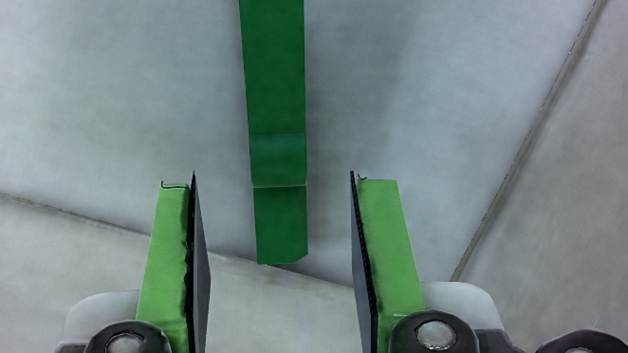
Tell me how far into the scene the spot at pixel [396, 65] sits, measured from the camera. Tell me briefly. Maybe 23.6 centimeters.
Estimate the left/right move needed to align the gripper with the spot at pixel [396, 65]. Tell me briefly. Approximately 3.3 centimeters to the right.
does the gripper's pointing line pass within 1 centimeter of the spot at pixel [322, 106]
(yes/no) No.
Camera view: the spot at pixel [605, 25] left or right of the gripper? Tell me briefly. The answer is right.
Measured only along the gripper's pointing direction, how far away from the fingertips is the spot at pixel [322, 106]? Tell me briefly. Approx. 7.8 centimeters.
